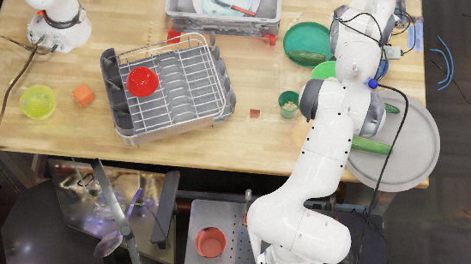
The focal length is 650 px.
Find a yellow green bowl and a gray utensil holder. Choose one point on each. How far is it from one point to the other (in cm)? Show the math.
Yellow green bowl: at (35, 107), depth ~ 219.2 cm
Gray utensil holder: at (113, 84), depth ~ 209.7 cm
Gap in the image plane ~ 29.0 cm
Depth gap = 219.2 - 209.7 = 9.5 cm
Total distance = sqrt(gap in the image plane**2 + depth gap**2) = sqrt(29.0**2 + 9.5**2) = 30.5 cm
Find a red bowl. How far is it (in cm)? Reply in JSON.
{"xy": [142, 77], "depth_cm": 211.6}
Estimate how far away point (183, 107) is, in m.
2.149
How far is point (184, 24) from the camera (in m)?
2.261
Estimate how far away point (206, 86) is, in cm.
215.3
